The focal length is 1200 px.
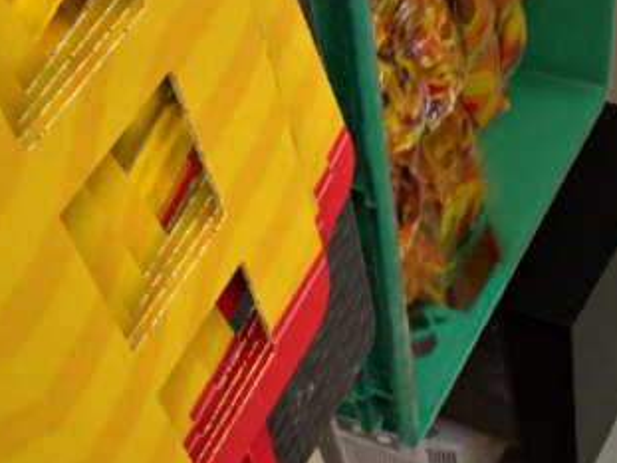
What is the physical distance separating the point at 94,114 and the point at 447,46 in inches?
24.08

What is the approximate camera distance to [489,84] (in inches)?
34.32

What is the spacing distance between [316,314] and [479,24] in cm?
55.8

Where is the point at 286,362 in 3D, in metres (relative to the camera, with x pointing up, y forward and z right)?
(-0.031, 0.284, -0.005)

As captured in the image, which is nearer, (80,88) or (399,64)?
(80,88)

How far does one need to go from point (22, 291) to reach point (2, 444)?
1.02 inches

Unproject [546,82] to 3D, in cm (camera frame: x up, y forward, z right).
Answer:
(12.4, 99.0, 19.8)

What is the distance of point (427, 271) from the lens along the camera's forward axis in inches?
33.77

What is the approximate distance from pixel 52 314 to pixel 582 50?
2.693 feet

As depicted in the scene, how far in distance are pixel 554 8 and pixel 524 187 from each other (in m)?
0.150

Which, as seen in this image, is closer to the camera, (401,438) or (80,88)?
(80,88)

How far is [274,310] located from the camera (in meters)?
0.271

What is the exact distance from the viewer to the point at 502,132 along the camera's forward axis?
95.3 centimetres

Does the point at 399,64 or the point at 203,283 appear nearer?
the point at 203,283

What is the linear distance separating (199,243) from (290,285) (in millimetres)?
42

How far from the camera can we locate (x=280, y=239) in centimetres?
26.5

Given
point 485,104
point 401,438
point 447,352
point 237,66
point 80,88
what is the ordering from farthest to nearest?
point 485,104 > point 447,352 > point 401,438 > point 237,66 > point 80,88

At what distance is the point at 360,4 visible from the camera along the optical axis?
525mm

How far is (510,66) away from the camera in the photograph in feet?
2.970

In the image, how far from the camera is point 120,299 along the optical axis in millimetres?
222

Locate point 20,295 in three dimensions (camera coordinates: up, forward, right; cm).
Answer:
(-1.0, 18.9, -4.5)

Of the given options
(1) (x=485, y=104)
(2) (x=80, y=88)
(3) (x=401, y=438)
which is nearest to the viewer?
(2) (x=80, y=88)

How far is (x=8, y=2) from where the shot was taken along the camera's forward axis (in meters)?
0.189
